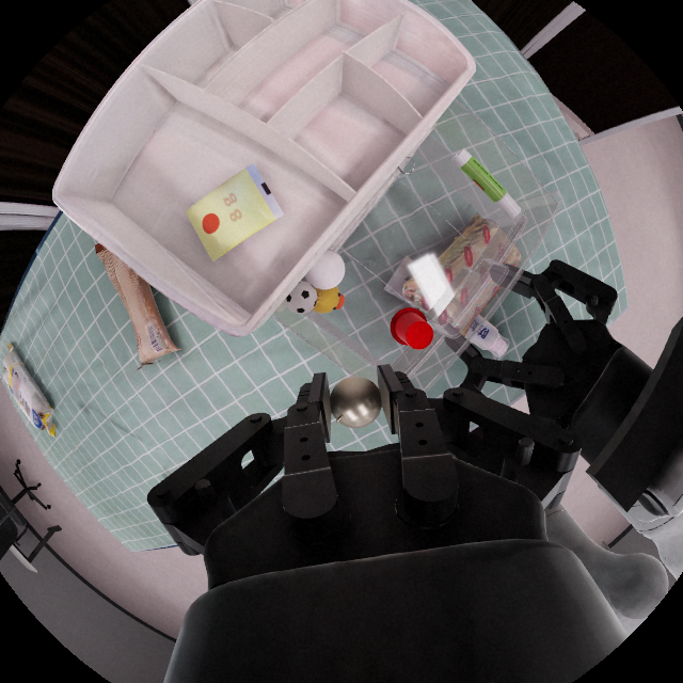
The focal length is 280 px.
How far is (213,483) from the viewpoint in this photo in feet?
0.247

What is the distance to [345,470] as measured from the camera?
74 millimetres

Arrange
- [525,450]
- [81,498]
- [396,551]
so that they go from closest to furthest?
[396,551] < [525,450] < [81,498]

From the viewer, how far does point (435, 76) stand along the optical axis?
12.3 centimetres

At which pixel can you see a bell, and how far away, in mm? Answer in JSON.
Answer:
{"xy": [361, 407], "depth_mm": 139}

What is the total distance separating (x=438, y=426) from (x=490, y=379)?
144 mm

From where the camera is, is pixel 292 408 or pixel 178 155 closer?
pixel 292 408

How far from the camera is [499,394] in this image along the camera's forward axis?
0.392 m

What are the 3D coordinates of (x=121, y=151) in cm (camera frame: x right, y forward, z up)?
(-14.3, 11.5, 12.4)

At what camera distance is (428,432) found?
0.076 m

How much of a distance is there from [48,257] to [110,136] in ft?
1.505

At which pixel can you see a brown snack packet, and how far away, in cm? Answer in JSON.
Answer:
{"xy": [136, 300], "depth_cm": 30.0}

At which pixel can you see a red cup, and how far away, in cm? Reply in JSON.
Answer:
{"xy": [406, 329], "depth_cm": 19.4}

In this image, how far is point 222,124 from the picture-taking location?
131 millimetres

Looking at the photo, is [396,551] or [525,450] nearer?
[396,551]

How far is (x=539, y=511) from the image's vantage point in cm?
4.5

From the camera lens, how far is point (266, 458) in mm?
103

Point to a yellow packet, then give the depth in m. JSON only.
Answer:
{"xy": [217, 223], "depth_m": 0.139}

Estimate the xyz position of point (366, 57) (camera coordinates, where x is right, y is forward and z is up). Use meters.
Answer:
(0.015, 0.107, 0.168)

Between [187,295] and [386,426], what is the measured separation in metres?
0.342

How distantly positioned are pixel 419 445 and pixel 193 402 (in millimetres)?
401
